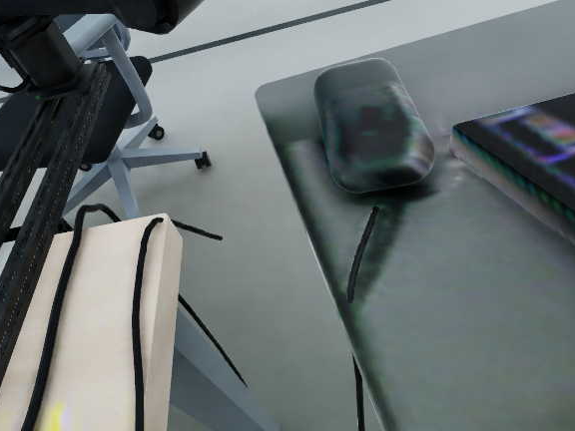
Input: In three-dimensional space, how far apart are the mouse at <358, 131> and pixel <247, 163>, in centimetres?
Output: 134.0 cm
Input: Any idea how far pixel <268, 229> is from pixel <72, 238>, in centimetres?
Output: 99.3 cm
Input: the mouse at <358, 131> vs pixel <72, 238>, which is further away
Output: pixel <72, 238>
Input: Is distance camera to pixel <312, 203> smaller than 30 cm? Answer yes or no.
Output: yes
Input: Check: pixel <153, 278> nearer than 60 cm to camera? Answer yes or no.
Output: yes
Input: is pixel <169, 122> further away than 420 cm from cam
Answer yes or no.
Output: no
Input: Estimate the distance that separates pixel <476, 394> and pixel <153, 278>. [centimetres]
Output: 22.2 cm
